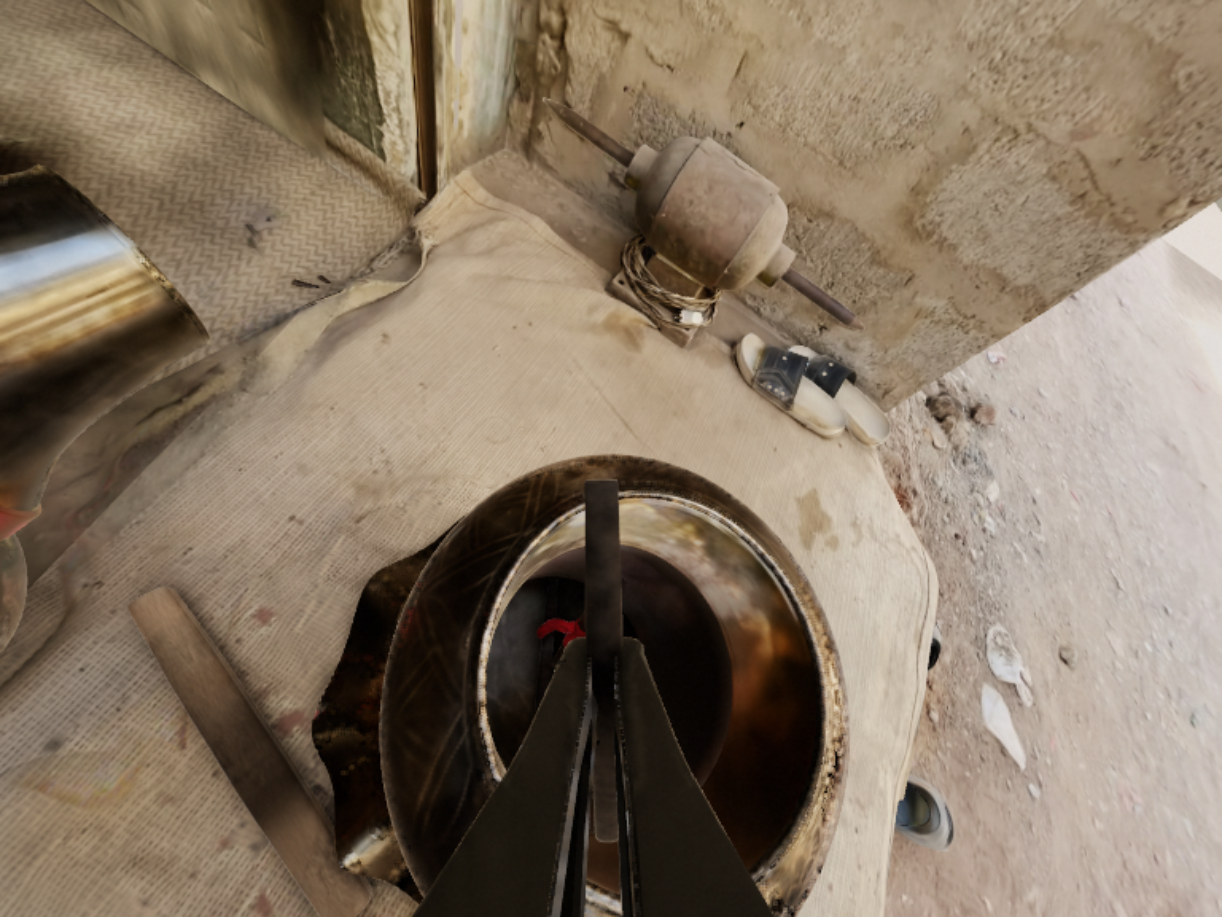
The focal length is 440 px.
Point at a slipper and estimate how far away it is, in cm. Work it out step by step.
Location: (829, 374)
Edge pixels: (809, 348), (884, 440)
Size in pixels = sqrt((884 - 809)^2 + (440 - 348)^2) = 119 px
True size ≈ 21.4 cm
Distance = focal length * true size / size in pixels = 440 * 21.4 / 119 = 79.1 cm
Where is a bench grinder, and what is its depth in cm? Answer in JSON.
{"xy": [683, 206], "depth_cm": 59.9}
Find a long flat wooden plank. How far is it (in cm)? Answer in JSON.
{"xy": [280, 795], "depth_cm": 34.4}
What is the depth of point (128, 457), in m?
0.44
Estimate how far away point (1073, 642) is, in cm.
133.2
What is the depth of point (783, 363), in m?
0.75
